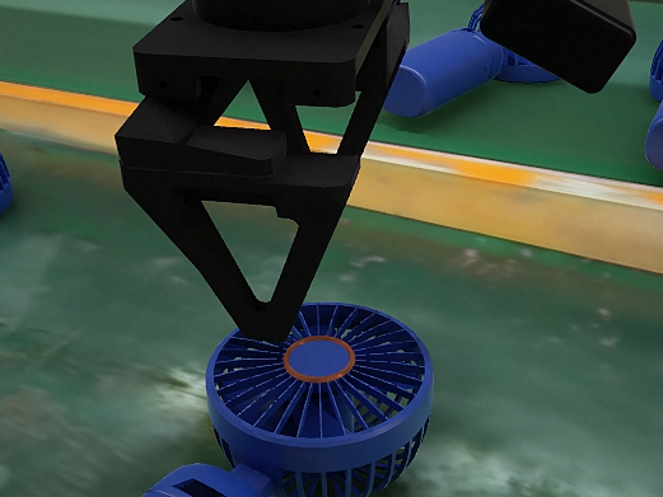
(1) Can you tell how far the spot at pixel [205, 27] is from the camera?
Solution: 27.5 centimetres
(2) Say how far the spot at pixel [383, 446] is from the spot at pixel [253, 390].
Solution: 5.1 centimetres
(3) Estimate how far from the lens the spot at pixel [383, 446] is.
Solution: 31.3 centimetres
